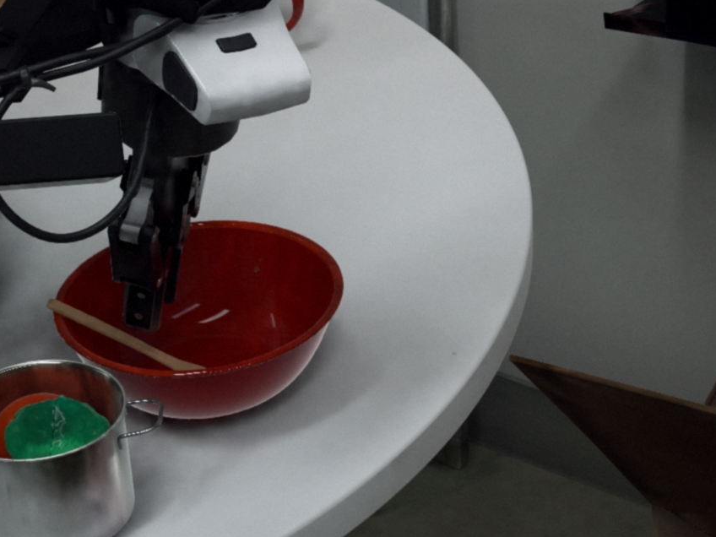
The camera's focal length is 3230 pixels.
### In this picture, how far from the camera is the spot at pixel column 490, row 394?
Around 10 ft

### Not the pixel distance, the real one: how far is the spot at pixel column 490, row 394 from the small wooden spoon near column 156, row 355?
Around 4 ft

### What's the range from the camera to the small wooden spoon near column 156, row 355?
Around 6 ft

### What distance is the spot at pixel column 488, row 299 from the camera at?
Around 6 ft

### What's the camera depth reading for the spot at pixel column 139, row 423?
Around 6 ft

